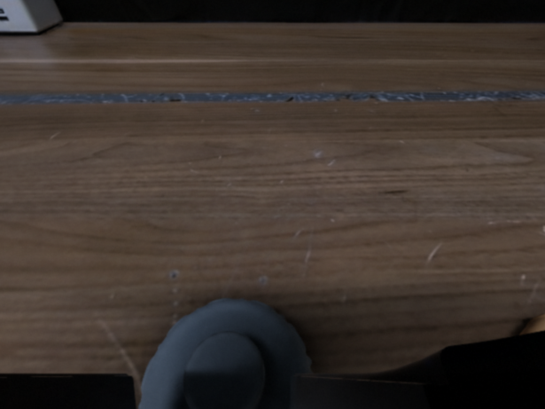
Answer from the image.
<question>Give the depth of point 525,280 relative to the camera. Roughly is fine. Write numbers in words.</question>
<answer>fourteen centimetres</answer>
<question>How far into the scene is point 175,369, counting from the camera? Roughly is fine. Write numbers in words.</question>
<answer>nine centimetres</answer>
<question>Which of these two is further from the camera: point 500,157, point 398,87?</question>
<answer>point 398,87</answer>
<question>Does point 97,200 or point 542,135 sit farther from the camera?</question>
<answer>point 542,135</answer>
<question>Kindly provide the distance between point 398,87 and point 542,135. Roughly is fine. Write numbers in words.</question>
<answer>thirteen centimetres</answer>
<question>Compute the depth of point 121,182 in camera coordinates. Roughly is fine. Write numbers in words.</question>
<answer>eighteen centimetres</answer>
